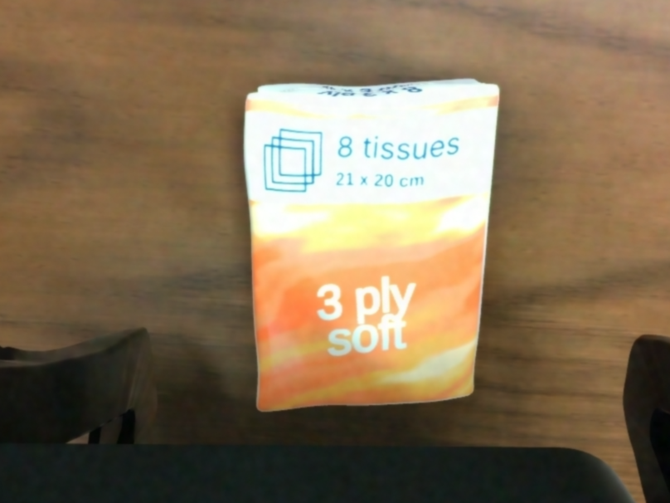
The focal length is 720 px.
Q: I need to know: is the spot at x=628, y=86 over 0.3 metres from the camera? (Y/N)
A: N
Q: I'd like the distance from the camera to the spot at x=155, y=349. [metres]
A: 0.194 metres
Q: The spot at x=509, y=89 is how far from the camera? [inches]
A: 6.3 inches
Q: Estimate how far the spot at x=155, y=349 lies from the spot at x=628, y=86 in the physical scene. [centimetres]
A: 13.6 centimetres
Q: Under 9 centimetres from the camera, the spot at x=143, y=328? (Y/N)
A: N
